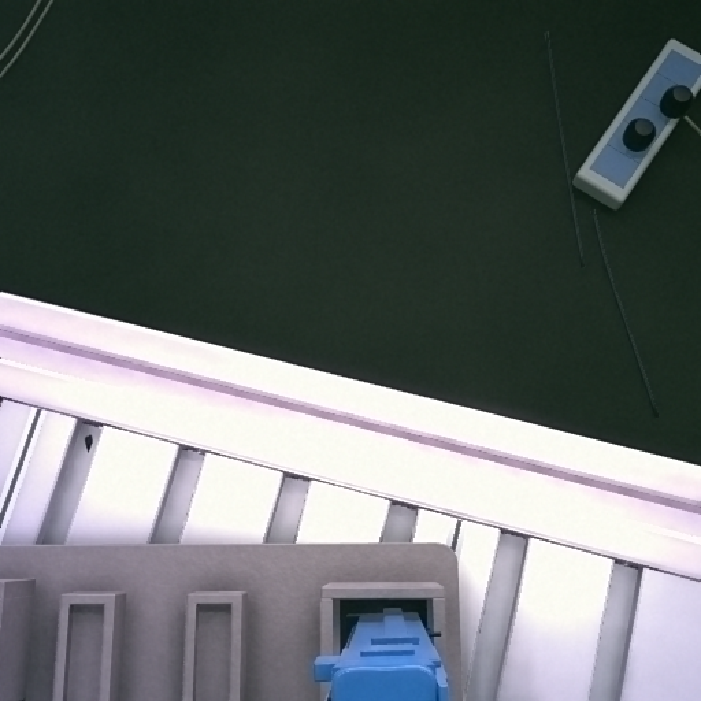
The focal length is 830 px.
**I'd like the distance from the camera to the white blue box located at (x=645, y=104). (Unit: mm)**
1155 mm.

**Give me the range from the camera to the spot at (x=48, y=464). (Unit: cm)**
30.4 cm.

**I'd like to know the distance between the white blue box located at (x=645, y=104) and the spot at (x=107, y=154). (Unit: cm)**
77.6 cm.

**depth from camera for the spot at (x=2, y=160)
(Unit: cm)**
122.4 cm.

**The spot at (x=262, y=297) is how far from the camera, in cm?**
115.9 cm.

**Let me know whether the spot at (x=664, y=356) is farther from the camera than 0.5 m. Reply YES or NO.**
YES.

